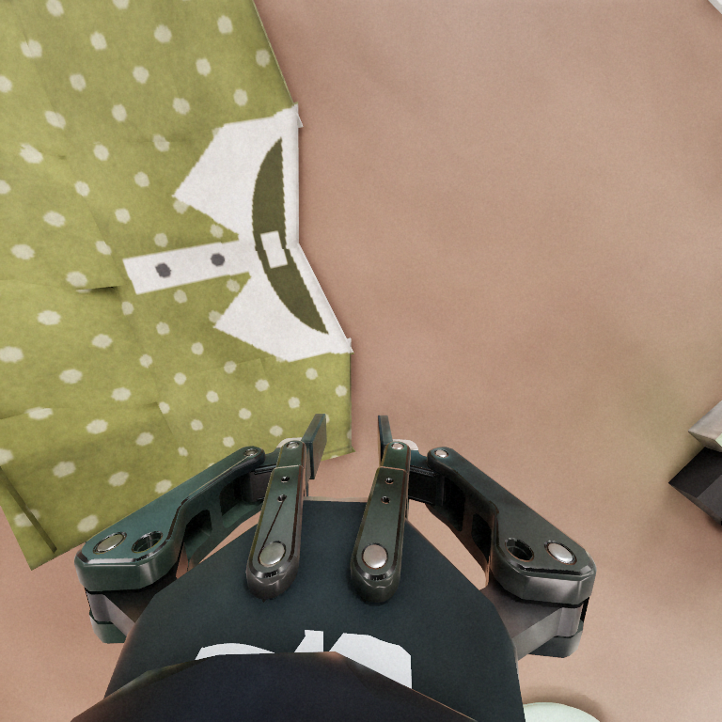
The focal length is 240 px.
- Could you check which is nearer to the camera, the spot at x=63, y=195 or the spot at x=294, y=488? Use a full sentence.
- Comparing the spot at x=63, y=195 and the spot at x=294, y=488, the smaller distance from the camera belongs to the spot at x=294, y=488.
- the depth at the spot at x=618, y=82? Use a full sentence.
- As far as I can tell, the spot at x=618, y=82 is 15.5 cm from the camera.
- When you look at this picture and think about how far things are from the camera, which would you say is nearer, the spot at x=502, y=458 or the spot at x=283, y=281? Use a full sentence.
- Between the spot at x=502, y=458 and the spot at x=283, y=281, the one more in the foreground is the spot at x=283, y=281.
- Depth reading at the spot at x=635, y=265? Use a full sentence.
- The spot at x=635, y=265 is at a depth of 17.7 cm.
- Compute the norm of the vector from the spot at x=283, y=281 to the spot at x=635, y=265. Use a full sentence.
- As the crow flies, the spot at x=283, y=281 to the spot at x=635, y=265 is 25.9 cm.
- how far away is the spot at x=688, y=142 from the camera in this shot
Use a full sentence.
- The spot at x=688, y=142 is at a depth of 16.3 cm.
